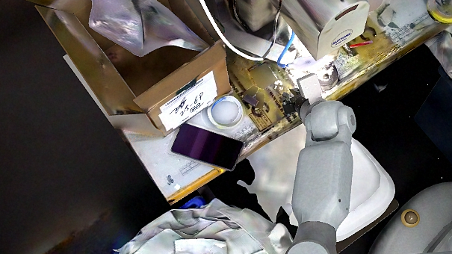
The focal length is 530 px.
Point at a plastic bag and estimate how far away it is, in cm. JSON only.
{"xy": [125, 23], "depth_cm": 116.8}
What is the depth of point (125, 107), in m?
1.13
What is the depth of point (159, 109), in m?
1.21
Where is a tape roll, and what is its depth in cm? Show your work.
Location: (226, 125)
Endpoints: (207, 112), (242, 112)
Span in pixels = 242 - 207 = 35 px
Real span ≈ 9.0 cm
Depth = focal length · real span / span in pixels = 530 · 9.0 / 35 = 136.3 cm
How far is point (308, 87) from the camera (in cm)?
112.3
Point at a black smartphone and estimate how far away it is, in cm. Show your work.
Location: (220, 156)
Endpoints: (176, 136), (238, 157)
Span in pixels = √((238 - 176)² + (157 - 136)²) = 65 px
Real span ≈ 16.9 cm
Depth = focal length · real span / span in pixels = 530 · 16.9 / 65 = 137.8 cm
